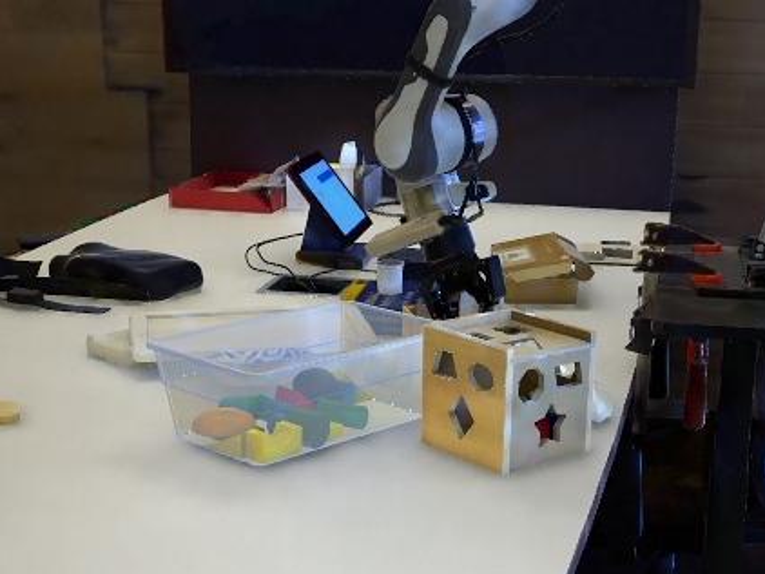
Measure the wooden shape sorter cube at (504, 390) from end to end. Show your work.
Real size ≈ 19.4 cm
Edges: (422, 389), (592, 392)
Size in pixels = √((592 - 422)² + (392 - 389)²) = 170 px
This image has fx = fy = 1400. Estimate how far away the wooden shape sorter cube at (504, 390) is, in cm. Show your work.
Depth = focal length · real size / size in pixels = 1400 · 19.4 / 170 = 159.8 cm
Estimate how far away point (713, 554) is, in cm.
191.9
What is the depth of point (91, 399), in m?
1.77
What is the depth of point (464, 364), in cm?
154.8
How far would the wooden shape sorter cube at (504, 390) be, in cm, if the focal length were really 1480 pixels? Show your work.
Depth = focal length · real size / size in pixels = 1480 · 19.4 / 170 = 168.9 cm
